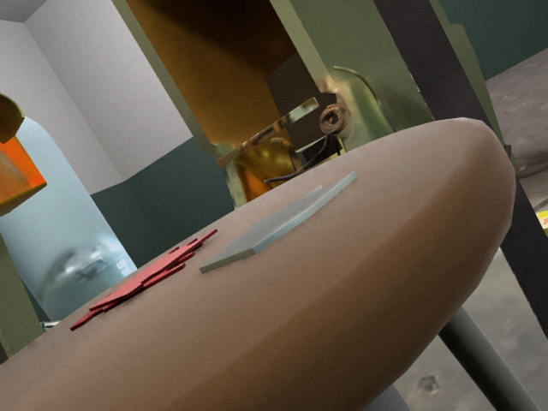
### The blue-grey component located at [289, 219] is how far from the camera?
About 175 mm

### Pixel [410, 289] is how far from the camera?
About 94 mm

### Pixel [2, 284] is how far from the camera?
About 440 mm

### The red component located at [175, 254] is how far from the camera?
About 269 mm

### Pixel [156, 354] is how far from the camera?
About 117 mm

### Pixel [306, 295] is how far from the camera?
About 97 mm

